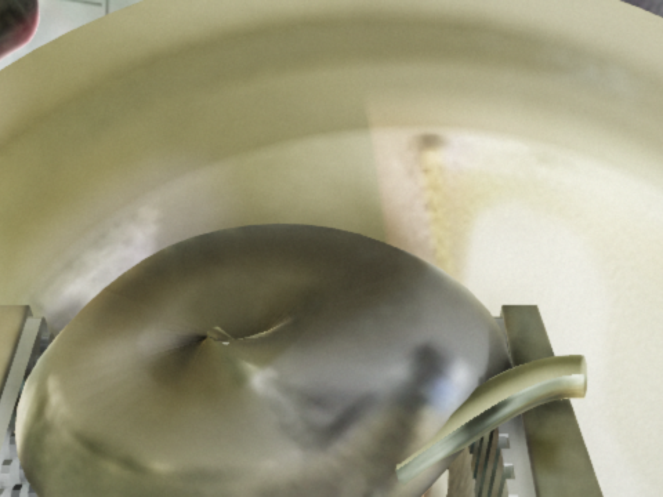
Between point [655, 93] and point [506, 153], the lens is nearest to point [506, 153].
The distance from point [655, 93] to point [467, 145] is 5cm.
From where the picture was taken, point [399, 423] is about 9cm away.
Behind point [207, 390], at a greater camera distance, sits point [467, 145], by 6cm.
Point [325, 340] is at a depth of 10cm.
